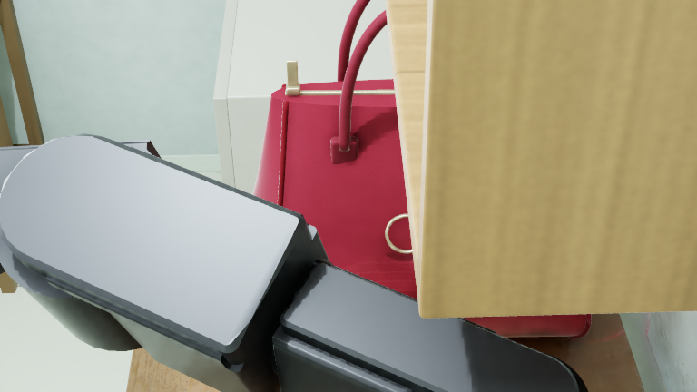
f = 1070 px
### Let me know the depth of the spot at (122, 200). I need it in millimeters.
559 mm or so.

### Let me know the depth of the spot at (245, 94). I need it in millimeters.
1514 mm or so.

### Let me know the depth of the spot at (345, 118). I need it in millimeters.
853 mm or so.

